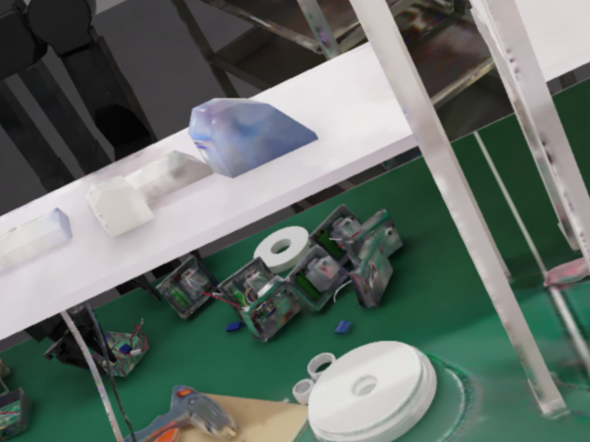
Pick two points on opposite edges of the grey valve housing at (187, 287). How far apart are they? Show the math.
Physical span ≈ 9.6 cm
Edges: (169, 304), (208, 269)
Span in pixels = √((208 - 169)² + (304 - 269)²) = 52 px
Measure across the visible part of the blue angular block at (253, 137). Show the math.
Physical span ≈ 8.9 cm
Edges: (235, 98), (265, 163)
Span in pixels = √((265 - 235)² + (163 - 98)²) = 72 px
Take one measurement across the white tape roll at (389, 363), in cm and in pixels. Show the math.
Physical span ≈ 18.8 cm
Edges: (311, 419), (423, 363)
Span in pixels = √((423 - 311)² + (419 - 363)²) = 125 px
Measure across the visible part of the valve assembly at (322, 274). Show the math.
Physical span ≈ 9.0 cm
Edges: (300, 300), (336, 260)
Span in pixels = √((336 - 300)² + (300 - 260)²) = 54 px
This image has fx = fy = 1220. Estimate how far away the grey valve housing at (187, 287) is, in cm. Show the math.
Distance from the camera = focal length · physical span / span in pixels = 1220 · 9.6 / 52 = 225.2 cm
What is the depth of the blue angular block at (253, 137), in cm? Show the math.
Distance from the camera = focal length · physical span / span in pixels = 1220 · 8.9 / 72 = 150.8 cm
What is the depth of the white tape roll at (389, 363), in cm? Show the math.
Distance from the camera = focal length · physical span / span in pixels = 1220 · 18.8 / 125 = 183.5 cm
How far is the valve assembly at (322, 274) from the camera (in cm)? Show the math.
Distance from the camera = focal length · physical span / span in pixels = 1220 · 9.0 / 54 = 203.3 cm
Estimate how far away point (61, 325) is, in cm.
209.2
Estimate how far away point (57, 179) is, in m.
2.68
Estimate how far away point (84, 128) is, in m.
2.68
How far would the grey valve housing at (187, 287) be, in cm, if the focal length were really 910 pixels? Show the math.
Distance from the camera = focal length · physical span / span in pixels = 910 · 9.6 / 52 = 168.0 cm
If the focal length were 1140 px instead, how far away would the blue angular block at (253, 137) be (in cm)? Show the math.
Distance from the camera = focal length · physical span / span in pixels = 1140 · 8.9 / 72 = 140.9 cm
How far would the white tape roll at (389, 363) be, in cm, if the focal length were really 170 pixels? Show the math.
Distance from the camera = focal length · physical span / span in pixels = 170 · 18.8 / 125 = 25.6 cm
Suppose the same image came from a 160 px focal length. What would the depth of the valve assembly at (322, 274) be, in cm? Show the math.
Distance from the camera = focal length · physical span / span in pixels = 160 · 9.0 / 54 = 26.7 cm
